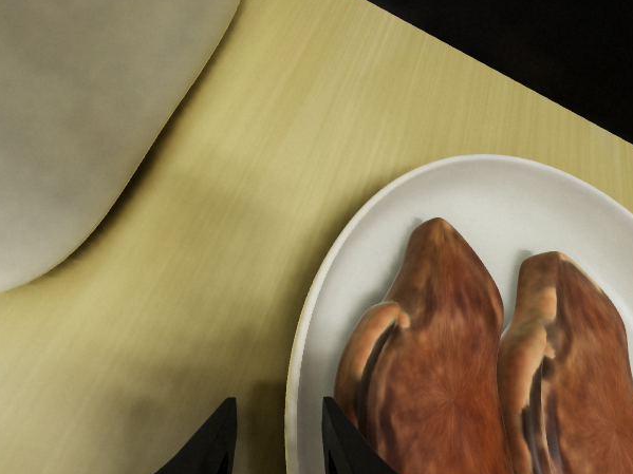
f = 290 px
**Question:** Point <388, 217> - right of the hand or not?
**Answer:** yes

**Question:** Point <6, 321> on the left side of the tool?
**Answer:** yes

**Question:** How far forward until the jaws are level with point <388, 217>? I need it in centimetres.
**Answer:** 5.3

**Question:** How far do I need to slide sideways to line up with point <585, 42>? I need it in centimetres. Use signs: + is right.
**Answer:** +26.1

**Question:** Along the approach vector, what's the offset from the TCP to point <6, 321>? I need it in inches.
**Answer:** 0.5

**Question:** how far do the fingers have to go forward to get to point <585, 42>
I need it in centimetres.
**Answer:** 20.0

